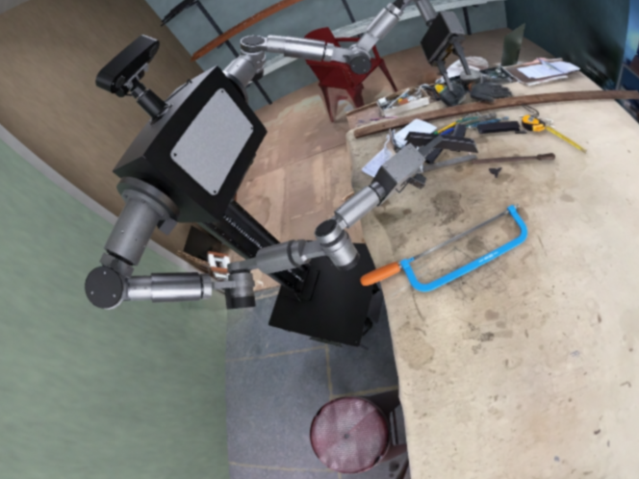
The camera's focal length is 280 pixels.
Which of the long wooden batten @ column 585, row 96 and the point at column 548, row 300 is at the greater distance from the camera? The long wooden batten @ column 585, row 96.
Depth reading at the black metal bar @ column 461, row 145 (millimetres)? It's 567 millimeters away.
What's the as-the-crow-flies distance from the round stool @ column 347, row 417 to the blue hacksaw @ column 384, row 274 (millimetres)? About 584 millimeters apart.
What distance is the blue hacksaw @ column 384, row 274 from the camera at (millimetres)? Approximately 712 millimeters.
How far off is the point at column 331, row 239 from whoever took this picture (millimetres)? 515 millimeters from the camera.
What's the distance between the black metal bar @ column 461, row 145 and the long wooden batten @ column 585, row 96 (millimetres)? approx 838 millimeters
Guess how far the round stool @ column 347, row 417 is from the lens. Report lengths in millimetres. Somewhere near 882 millimeters.
